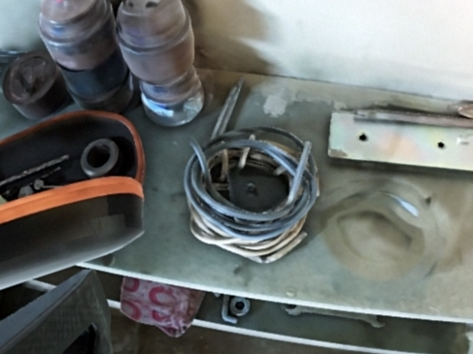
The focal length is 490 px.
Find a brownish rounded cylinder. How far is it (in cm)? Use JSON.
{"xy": [156, 57], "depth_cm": 30.2}
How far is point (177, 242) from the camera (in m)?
0.351
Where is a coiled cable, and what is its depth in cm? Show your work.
Position in the image: (197, 163)
Opposite edges: (185, 190), (315, 177)
Size in the image = √((315 - 185)² + (190 - 177)²) = 131 px
Actual size ≈ 8.9 cm
Depth = focal length · actual size / size in the image = 490 · 8.9 / 131 = 33.3 cm
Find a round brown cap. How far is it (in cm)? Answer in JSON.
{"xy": [34, 75], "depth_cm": 37.1}
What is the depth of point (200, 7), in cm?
33.2
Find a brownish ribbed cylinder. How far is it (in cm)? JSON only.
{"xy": [65, 29], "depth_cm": 28.9}
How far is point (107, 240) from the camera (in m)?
0.268
